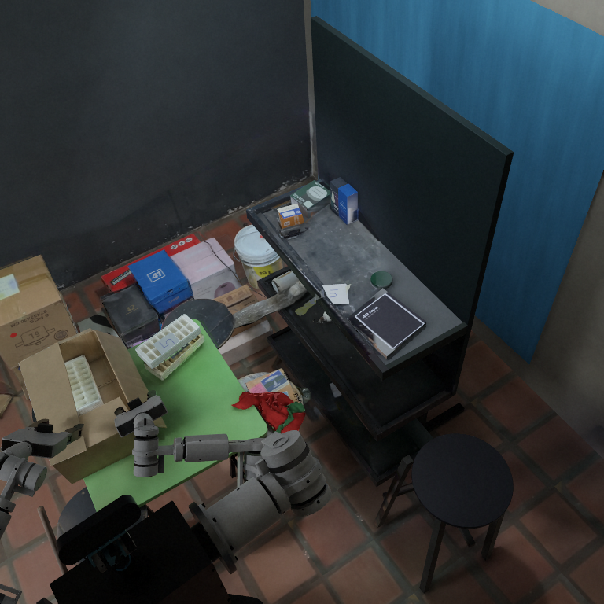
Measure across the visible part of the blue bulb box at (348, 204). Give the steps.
True size ≈ 15.4 cm
Edges: (348, 184), (348, 223)
Apparent size = 223 − 184 = 39 px
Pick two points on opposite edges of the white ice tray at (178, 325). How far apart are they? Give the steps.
True size ≈ 9.3 cm
Edges: (173, 334), (192, 320)
Apparent size = √((192 − 173)² + (334 − 320)²) = 24 px
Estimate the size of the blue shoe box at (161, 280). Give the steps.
True size ≈ 31.0 cm
Edges: (147, 257), (176, 304)
Apparent size = √((176 − 147)² + (304 − 257)²) = 55 px
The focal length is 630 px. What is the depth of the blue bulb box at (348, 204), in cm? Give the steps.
Depth = focal length × true size / apparent size = 630 × 15.4 / 39 = 248.8 cm
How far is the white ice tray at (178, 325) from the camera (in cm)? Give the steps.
Depth = focal length × true size / apparent size = 630 × 9.3 / 24 = 244.1 cm
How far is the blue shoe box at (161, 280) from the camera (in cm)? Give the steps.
Depth = focal length × true size / apparent size = 630 × 31.0 / 55 = 355.1 cm
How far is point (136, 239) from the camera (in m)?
3.84
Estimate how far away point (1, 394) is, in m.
3.28
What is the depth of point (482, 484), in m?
2.15
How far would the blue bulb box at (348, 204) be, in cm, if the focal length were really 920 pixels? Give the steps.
Depth = focal length × true size / apparent size = 920 × 15.4 / 39 = 363.3 cm
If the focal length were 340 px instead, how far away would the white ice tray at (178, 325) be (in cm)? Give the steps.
Depth = focal length × true size / apparent size = 340 × 9.3 / 24 = 131.8 cm
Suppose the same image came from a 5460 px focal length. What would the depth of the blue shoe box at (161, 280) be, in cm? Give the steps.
Depth = focal length × true size / apparent size = 5460 × 31.0 / 55 = 3077.5 cm
